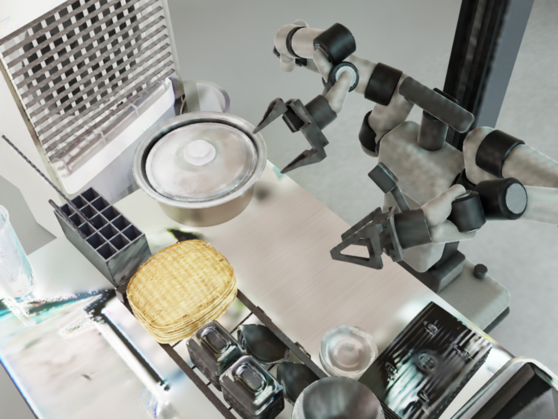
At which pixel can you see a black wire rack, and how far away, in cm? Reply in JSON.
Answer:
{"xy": [272, 326], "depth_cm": 113.5}

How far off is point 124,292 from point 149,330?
0.307ft

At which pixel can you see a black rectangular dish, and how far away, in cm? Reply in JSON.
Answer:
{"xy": [253, 395], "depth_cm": 98.7}

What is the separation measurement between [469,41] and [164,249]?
28.98 inches

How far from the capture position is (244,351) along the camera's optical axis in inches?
41.99

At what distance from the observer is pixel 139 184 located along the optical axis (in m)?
1.269

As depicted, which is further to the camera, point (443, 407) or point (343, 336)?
point (343, 336)

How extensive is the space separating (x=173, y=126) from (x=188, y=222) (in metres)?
0.229

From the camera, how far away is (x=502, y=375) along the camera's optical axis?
1.048m

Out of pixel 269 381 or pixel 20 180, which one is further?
pixel 20 180

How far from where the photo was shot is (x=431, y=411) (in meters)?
0.988

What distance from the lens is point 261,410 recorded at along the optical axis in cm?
99.2

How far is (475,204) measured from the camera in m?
0.931

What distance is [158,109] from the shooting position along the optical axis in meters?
2.011

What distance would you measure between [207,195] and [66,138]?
0.707 m

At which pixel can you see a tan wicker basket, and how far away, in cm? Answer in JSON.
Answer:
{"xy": [188, 313], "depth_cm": 107.9}

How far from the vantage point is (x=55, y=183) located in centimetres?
181.1

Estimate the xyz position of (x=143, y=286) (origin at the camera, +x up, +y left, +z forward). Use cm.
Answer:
(-13.5, 23.9, 110.3)

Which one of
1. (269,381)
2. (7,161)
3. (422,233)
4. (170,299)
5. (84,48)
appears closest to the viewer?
(422,233)

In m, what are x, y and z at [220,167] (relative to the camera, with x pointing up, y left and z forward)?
(0.085, 0.119, 1.280)

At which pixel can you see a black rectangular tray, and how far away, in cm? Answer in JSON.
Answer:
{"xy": [446, 362], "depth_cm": 103.5}
